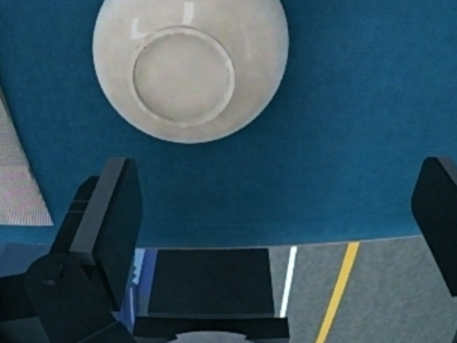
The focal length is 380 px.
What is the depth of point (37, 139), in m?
0.263
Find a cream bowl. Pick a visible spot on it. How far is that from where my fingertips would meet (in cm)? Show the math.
Where the fingertips would meet: at (283, 171), depth ≈ 11.4 cm
Cream bowl: at (215, 33), depth ≈ 16.8 cm
Forward = object depth − fingertip depth = 16.8 − 11.4 = 5.4 cm
Right of the fingertips ≈ -2.3 cm
Down from the fingertips ≈ -5.8 cm
Total distance = √(forward² + right² + down²) = √(5.4² + (-2.3)² + (-5.8)²) = 8.3 cm
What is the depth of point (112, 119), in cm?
25.5
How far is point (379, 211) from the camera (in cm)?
30.3
